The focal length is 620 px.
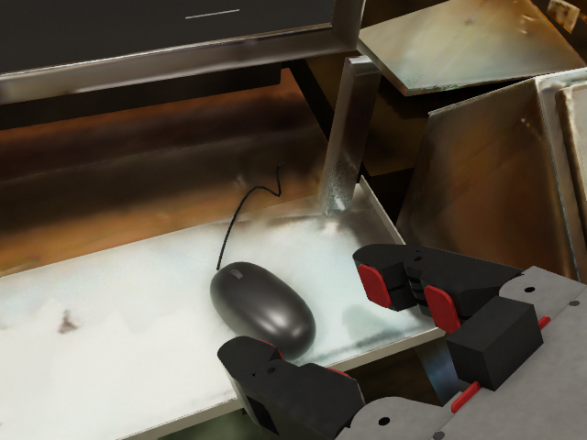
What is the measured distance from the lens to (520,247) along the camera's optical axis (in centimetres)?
53.3

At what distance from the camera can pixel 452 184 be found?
0.622 m

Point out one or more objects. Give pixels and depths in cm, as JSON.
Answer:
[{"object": "computer mouse", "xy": [242, 291], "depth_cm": 50.8}]

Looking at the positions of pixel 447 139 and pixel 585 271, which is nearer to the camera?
pixel 585 271

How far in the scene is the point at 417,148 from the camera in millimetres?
719

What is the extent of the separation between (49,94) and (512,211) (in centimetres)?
38.0

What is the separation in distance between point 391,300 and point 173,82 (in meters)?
0.364

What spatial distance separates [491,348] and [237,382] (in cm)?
16.5

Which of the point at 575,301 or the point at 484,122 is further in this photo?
the point at 484,122

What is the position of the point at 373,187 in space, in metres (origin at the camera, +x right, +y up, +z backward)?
(0.091, 0.037, -0.703)

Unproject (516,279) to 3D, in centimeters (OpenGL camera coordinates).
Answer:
(13.3, -3.5, -36.7)

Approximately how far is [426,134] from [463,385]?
282 mm

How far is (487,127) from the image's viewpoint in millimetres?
545

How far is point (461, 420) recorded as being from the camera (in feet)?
0.911

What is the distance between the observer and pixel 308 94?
2.705 ft

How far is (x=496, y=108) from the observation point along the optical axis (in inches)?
20.72

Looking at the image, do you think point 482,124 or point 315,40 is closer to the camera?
point 315,40

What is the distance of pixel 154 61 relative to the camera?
42.7cm
